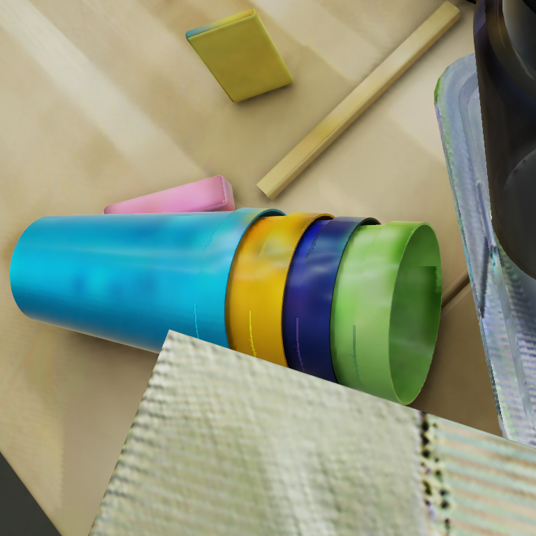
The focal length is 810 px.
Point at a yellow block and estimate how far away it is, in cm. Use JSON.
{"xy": [253, 54], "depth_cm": 48.3}
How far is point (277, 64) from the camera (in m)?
0.50
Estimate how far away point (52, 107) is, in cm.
55.4
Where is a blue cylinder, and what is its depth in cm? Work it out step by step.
Pixel: (98, 259)
Edges: (147, 213), (152, 352)
Size in pixels = √((152 - 147)² + (352 - 213)²) = 139 px
Actual size ≈ 7.5 cm
Distance from the camera = focal length × actual size / size in pixels = 810 × 7.5 / 139 = 43.7 cm
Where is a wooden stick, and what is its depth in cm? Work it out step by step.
Pixel: (338, 121)
Edges: (263, 193), (455, 7)
Size in pixels = √((455 - 263)² + (193 - 7)²) = 267 px
Actual size ≈ 16.7 cm
Distance from the camera = focal length × actual size / size in pixels = 810 × 16.7 / 267 = 50.7 cm
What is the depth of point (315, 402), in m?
0.24
